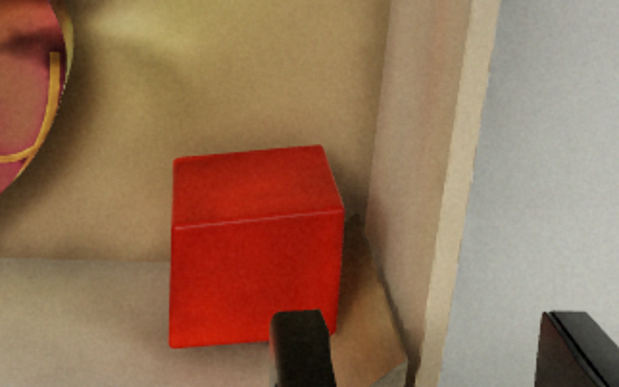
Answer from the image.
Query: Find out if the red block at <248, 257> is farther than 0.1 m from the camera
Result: yep
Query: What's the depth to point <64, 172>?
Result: 25 cm
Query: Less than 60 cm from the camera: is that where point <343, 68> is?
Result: yep
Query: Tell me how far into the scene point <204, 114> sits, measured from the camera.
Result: 24 cm
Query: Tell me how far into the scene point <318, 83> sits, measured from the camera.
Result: 24 cm
